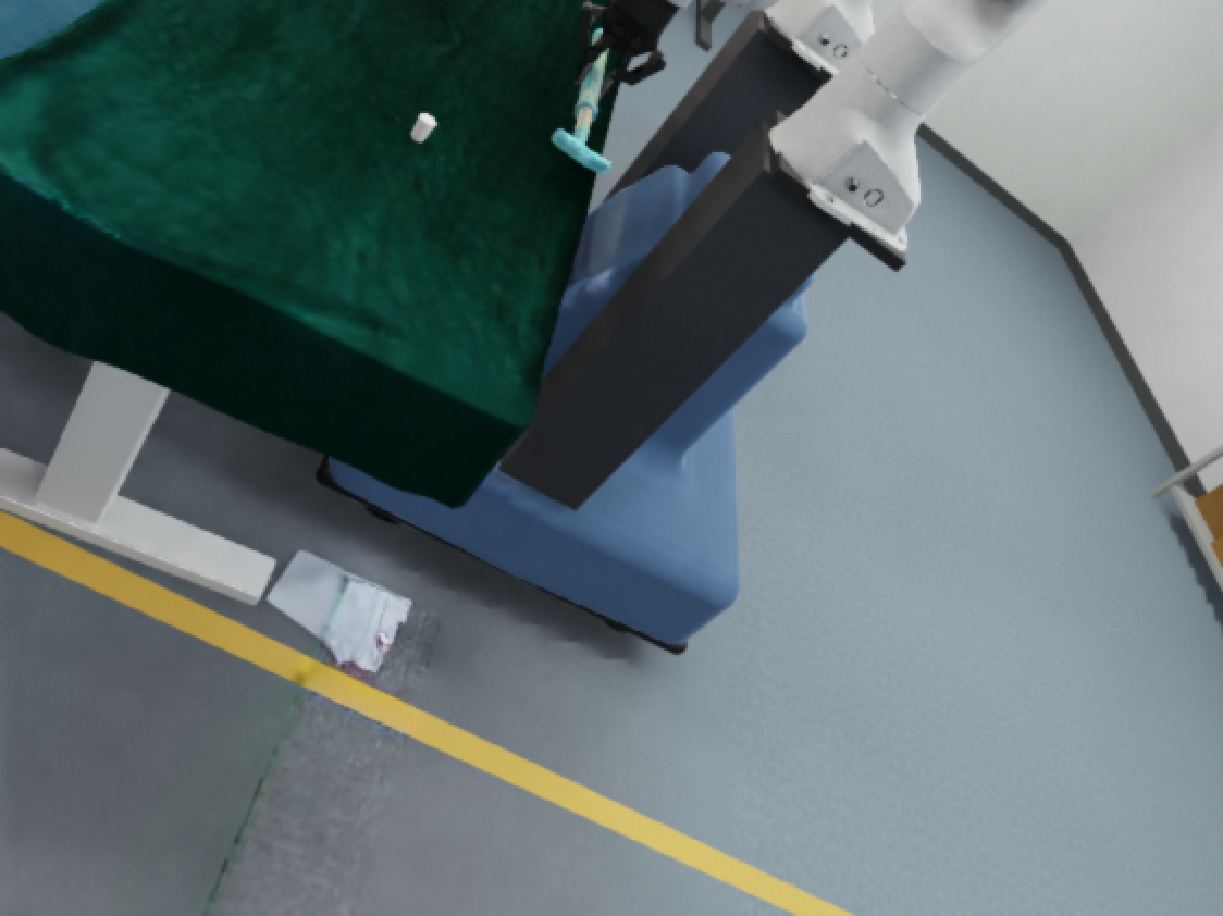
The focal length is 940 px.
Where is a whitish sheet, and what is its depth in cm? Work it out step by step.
Location: (329, 601)
Edge pixels: (276, 584), (393, 640)
Span in pixels = sqrt((393 - 276)^2 + (640 - 584)^2) = 130 px
True span: about 19.2 cm
Distance from the camera = focal length * true span / span in pixels = 940 * 19.2 / 130 = 138.8 cm
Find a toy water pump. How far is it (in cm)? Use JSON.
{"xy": [595, 162], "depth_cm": 114.5}
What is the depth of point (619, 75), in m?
1.28
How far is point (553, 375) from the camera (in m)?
1.44
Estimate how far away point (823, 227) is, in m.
1.15
